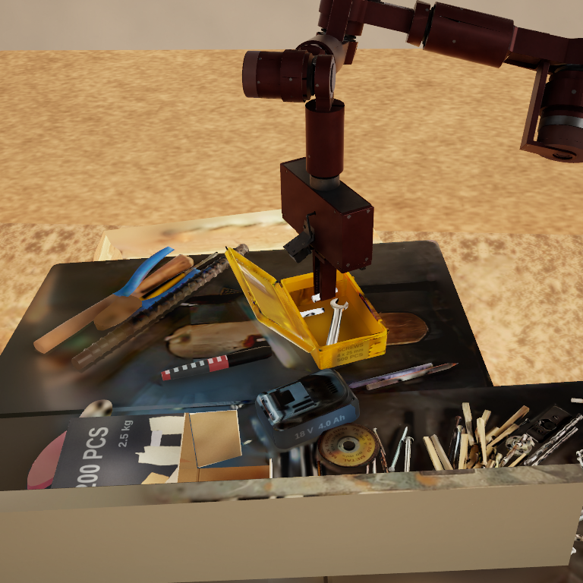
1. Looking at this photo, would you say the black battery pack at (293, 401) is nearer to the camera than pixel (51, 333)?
yes
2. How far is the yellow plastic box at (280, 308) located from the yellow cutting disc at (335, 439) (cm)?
roughly 23.0 cm
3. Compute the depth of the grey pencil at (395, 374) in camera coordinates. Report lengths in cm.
roughly 111.4 cm
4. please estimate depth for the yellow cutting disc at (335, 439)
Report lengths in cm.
roughly 101.8 cm
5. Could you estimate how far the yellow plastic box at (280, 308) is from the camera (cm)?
roughly 117.0 cm
